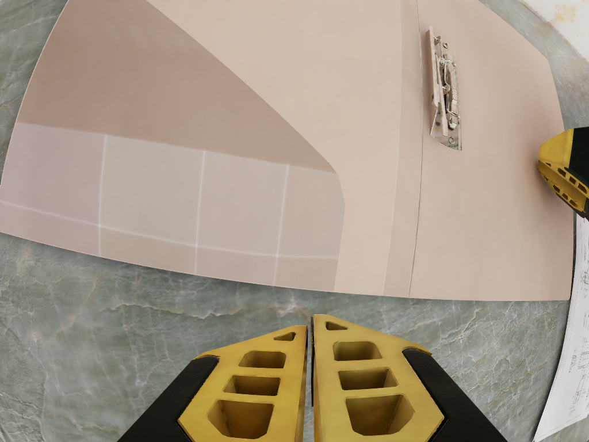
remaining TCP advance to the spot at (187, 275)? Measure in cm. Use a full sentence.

The spot at (187, 275) lies ahead of the gripper tips, along the gripper axis, by 5.1 centimeters.

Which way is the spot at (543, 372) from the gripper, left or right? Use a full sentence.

In the photo, the spot at (543, 372) is found to the right of the gripper.

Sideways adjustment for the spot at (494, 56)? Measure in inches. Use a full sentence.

The left/right displacement of the spot at (494, 56) relative to the tool tip is 7.3 inches to the right.

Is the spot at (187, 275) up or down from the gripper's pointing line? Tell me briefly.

Shift down.

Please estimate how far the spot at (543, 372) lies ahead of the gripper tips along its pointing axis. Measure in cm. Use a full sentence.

The along-axis distance from the fingertips to the spot at (543, 372) works out to 6.7 centimeters.

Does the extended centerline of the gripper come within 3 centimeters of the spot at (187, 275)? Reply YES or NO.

NO

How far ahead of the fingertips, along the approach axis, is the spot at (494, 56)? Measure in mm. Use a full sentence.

The fingertips would draw level with the spot at (494, 56) after a forward move of 203 millimeters.

